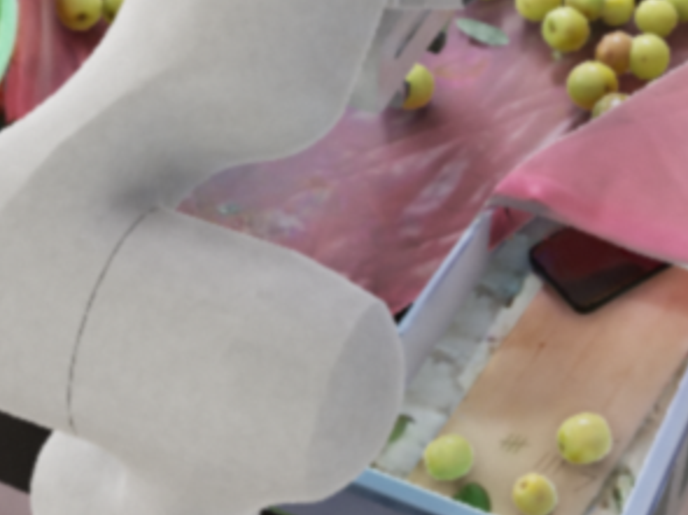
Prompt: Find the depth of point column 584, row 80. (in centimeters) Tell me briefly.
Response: Approximately 179 centimeters.

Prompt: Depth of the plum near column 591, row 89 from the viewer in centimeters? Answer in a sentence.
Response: The plum near column 591, row 89 sits about 179 centimeters away.

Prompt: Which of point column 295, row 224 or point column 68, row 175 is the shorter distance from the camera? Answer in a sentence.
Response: That's point column 68, row 175.

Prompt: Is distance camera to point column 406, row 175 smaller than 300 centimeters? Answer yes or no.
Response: Yes.

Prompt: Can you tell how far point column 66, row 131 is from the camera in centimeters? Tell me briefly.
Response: Estimated at 102 centimeters.

